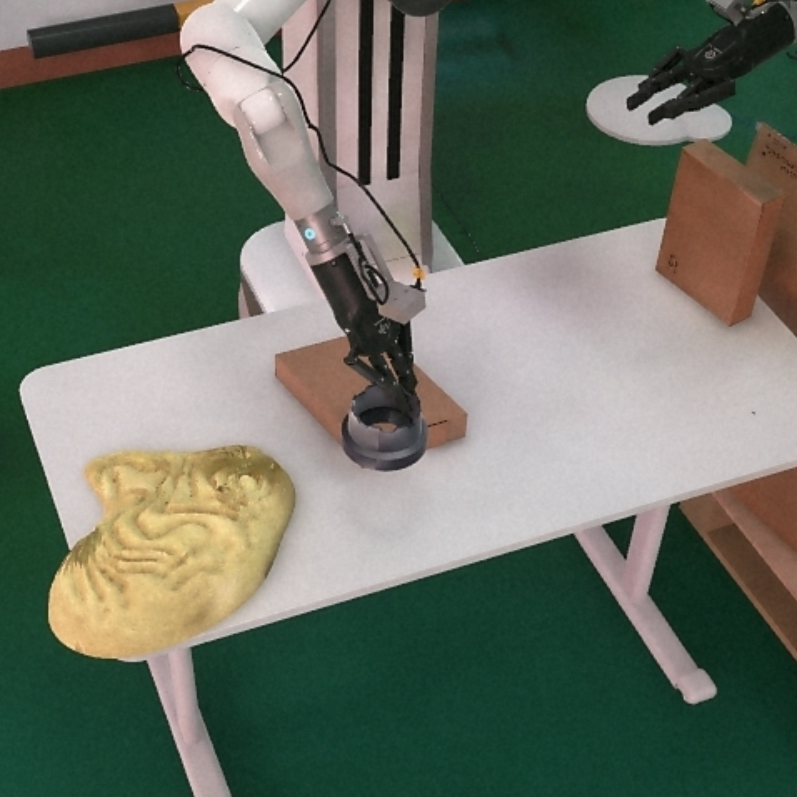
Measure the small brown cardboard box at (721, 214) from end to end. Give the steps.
Physical size ≈ 24.5 cm
Endpoints: (696, 301), (737, 161)
Size in the image = sqrt((737 - 696)^2 + (301 - 161)^2) = 146 px
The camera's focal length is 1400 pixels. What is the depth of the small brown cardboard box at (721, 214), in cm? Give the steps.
Depth = focal length * physical size / size in the image = 1400 * 24.5 / 146 = 234.9 cm
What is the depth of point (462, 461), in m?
2.060
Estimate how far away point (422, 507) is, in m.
1.996
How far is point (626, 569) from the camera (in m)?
2.698
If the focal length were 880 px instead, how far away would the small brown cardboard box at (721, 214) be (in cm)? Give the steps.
Depth = focal length * physical size / size in the image = 880 * 24.5 / 146 = 147.7 cm
